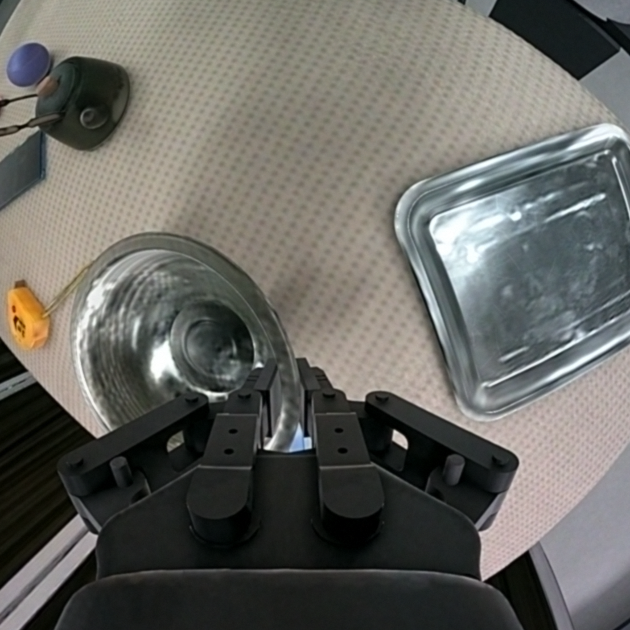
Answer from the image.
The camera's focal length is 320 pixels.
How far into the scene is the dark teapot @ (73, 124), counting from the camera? 198 mm
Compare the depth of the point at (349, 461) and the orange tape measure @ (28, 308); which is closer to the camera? The point at (349, 461)
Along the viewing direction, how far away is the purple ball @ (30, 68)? 198 mm
